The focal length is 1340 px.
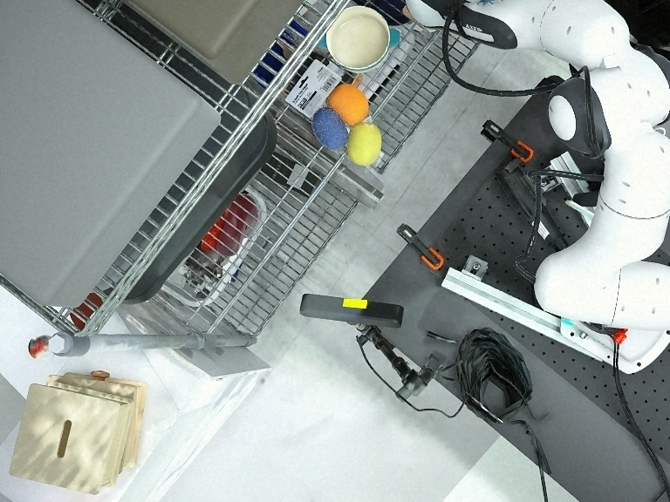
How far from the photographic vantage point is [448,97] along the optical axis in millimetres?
3370

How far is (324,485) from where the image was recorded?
10.964 ft

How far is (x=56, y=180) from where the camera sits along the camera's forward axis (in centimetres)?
167.0

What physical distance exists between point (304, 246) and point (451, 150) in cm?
44.1

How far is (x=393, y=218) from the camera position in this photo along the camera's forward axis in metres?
3.366

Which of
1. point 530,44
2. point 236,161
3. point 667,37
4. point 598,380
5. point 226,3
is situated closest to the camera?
point 226,3

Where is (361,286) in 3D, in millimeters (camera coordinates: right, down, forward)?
(67, 89, 3363)

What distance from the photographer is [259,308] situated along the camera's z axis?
11.110ft

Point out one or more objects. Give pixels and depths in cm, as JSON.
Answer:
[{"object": "wooden box", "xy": [50, 437], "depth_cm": 233.8}]

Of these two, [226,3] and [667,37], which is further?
[667,37]

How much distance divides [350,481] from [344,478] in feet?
0.057

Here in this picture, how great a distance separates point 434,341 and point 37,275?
3.519 feet

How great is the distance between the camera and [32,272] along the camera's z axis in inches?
65.57

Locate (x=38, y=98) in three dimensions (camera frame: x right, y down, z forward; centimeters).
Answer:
(-37.1, -19.1, 167.9)

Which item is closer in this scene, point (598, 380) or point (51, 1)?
point (51, 1)

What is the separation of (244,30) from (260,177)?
1761 mm

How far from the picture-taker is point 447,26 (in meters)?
2.123

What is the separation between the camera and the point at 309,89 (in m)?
2.638
